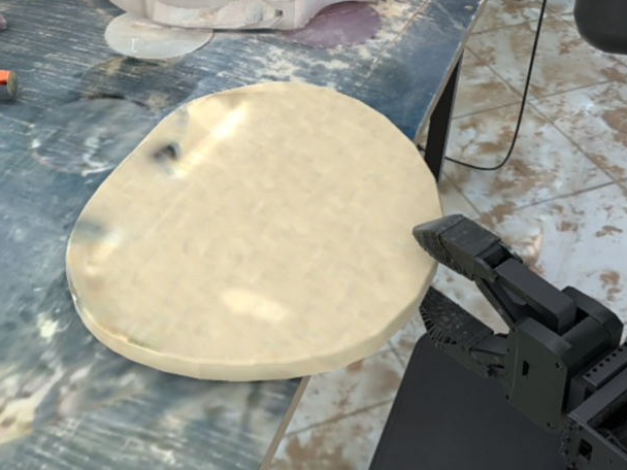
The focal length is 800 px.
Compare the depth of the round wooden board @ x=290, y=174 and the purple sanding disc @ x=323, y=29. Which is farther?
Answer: The purple sanding disc sits farther back.
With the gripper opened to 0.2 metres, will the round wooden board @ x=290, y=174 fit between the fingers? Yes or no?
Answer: no
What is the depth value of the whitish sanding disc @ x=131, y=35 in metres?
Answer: It's 0.916 metres away.
